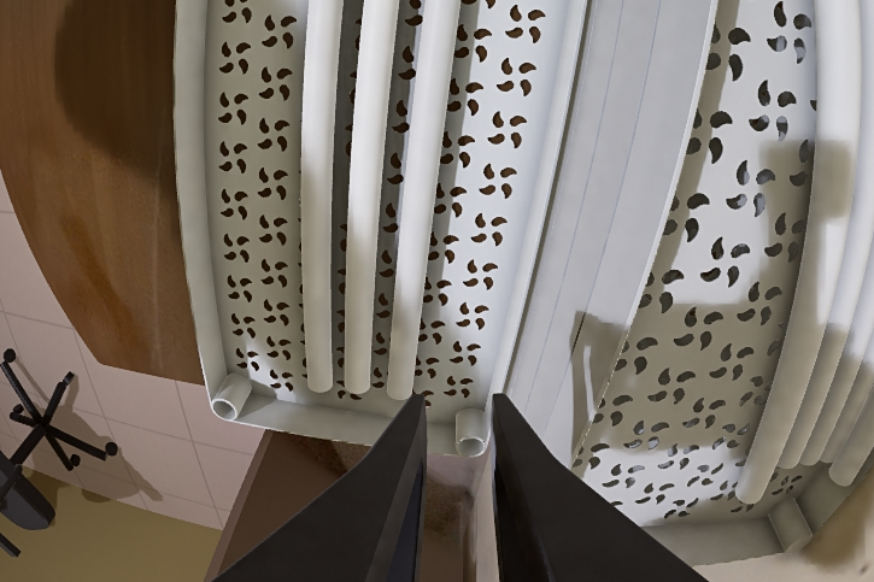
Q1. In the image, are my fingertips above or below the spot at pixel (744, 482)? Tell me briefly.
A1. The fingertips appear above the spot at pixel (744, 482) in the image.

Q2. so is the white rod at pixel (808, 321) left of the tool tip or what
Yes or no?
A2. no

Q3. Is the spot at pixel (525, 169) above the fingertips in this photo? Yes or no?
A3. Yes.

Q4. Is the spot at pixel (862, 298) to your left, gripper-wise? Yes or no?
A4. no

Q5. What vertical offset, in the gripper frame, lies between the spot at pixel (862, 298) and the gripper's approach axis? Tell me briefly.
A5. Around 0.3 inches up, I think.

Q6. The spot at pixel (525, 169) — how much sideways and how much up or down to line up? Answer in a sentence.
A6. You'd go 1.5 inches to the right and 0.6 inches up.

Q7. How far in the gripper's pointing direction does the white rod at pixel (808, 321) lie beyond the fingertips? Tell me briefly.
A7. 1.8 inches or so.

